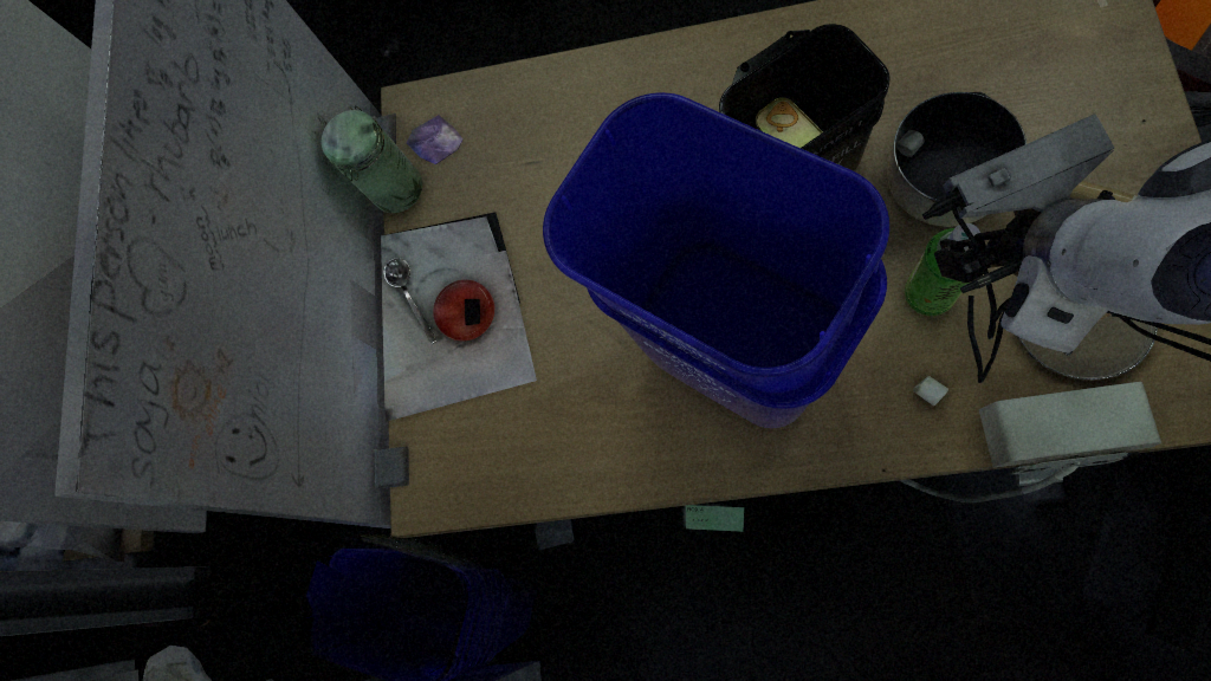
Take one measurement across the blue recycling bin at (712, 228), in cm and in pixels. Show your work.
Real size ≈ 29.5 cm
Opposite edges: (583, 151), (854, 312)
Apparent size = √((854 - 583)² + (312 - 151)²) = 315 px
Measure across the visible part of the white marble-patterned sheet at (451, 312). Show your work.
Real size ≈ 21.2 cm
Opposite edges: (383, 328), (517, 297)
Apparent size = √((517 - 383)² + (328 - 297)²) = 138 px
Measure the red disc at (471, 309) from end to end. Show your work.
Real size ≈ 9.3 cm
Opposite edges: (432, 309), (494, 309)
Apparent size = 494 - 432 = 62 px
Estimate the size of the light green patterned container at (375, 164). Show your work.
Real size ≈ 18.0 cm
Opposite edges: (331, 119), (414, 203)
Apparent size = √((414 - 331)² + (203 - 119)²) = 118 px
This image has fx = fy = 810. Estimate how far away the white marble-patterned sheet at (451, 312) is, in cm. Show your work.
Distance from the camera = focal length · real size / apparent size = 810 · 21.2 / 138 = 124.4 cm
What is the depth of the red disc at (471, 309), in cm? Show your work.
Distance from the camera = focal length · real size / apparent size = 810 · 9.3 / 62 = 121.5 cm
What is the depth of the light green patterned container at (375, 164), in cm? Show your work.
Distance from the camera = focal length · real size / apparent size = 810 · 18.0 / 118 = 123.6 cm
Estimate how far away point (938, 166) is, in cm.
113.9
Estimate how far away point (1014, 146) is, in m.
1.08
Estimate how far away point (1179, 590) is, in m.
1.52
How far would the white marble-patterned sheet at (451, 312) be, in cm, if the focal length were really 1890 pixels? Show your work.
Distance from the camera = focal length · real size / apparent size = 1890 · 21.2 / 138 = 290.3 cm
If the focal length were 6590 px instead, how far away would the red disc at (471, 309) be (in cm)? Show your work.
Distance from the camera = focal length · real size / apparent size = 6590 · 9.3 / 62 = 988.5 cm
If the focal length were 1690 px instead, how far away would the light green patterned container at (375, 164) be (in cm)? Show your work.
Distance from the camera = focal length · real size / apparent size = 1690 · 18.0 / 118 = 257.8 cm
